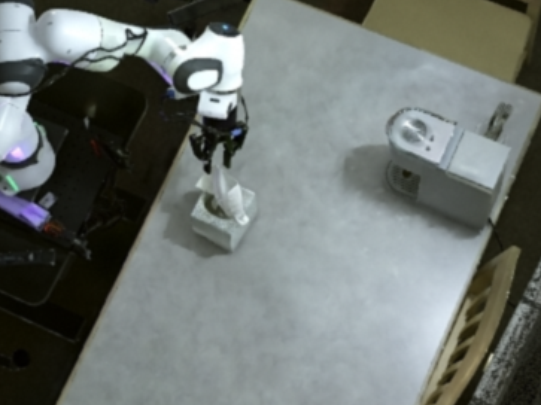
[request] In three-dimensional space, how far apart are the white tissue @ <221, 182> and pixel <175, 314>? I need it in cm.
[reply] Best guess: 35 cm.
[request] How distant is the gray coffee maker @ <437, 149> from the tissue box @ <210, 219>? I need it in cm.
[reply] 54 cm or so.
[request] Depth to the gray coffee maker @ <437, 149>, please. I need it in cm.
[reply] Close to 378 cm.
[request] From where this photo was taken, how far away is pixel <30, 298>? I need it in cm.
[reply] I'd say 406 cm.
